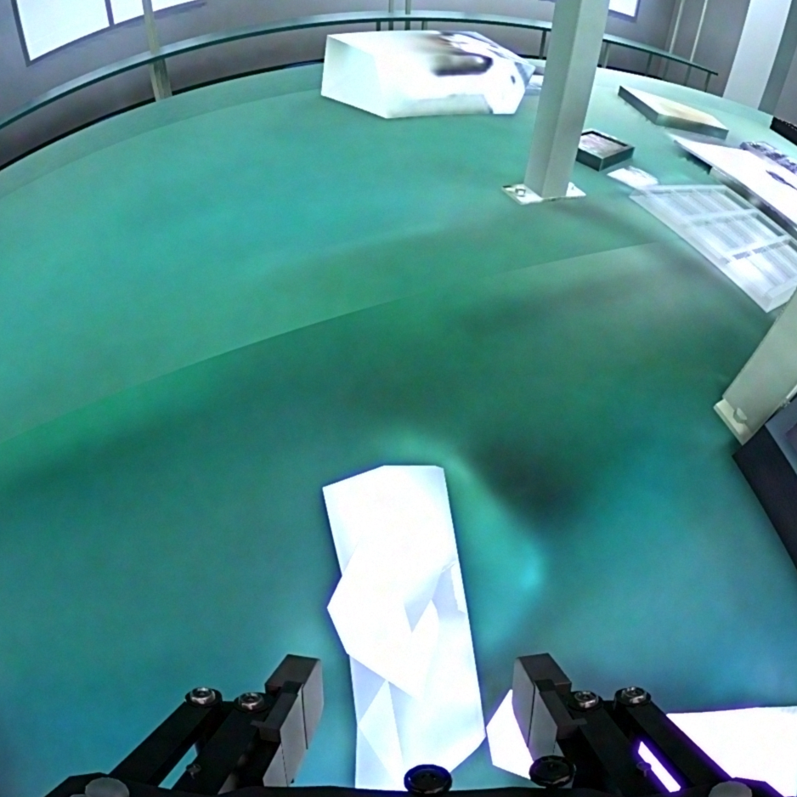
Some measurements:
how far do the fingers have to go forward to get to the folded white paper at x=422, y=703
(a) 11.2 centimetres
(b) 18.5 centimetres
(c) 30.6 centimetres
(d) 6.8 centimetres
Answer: d
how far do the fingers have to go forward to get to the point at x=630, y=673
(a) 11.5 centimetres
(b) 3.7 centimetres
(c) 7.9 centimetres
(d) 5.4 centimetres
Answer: c
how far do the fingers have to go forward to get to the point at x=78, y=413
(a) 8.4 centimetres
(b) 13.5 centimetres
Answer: b
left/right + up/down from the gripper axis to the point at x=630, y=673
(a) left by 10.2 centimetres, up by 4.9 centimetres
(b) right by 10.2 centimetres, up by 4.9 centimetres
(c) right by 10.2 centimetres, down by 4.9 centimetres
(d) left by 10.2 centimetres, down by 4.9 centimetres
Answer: c
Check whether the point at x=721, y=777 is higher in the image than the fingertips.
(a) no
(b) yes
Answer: a
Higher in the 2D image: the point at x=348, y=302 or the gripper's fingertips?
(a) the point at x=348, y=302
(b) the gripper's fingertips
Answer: a
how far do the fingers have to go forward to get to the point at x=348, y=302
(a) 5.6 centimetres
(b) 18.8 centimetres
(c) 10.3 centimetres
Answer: b
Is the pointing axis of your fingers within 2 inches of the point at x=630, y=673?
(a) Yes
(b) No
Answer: b
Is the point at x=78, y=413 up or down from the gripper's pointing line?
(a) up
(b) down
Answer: a
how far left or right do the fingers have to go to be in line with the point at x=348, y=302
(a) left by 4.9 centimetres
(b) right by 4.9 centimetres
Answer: a
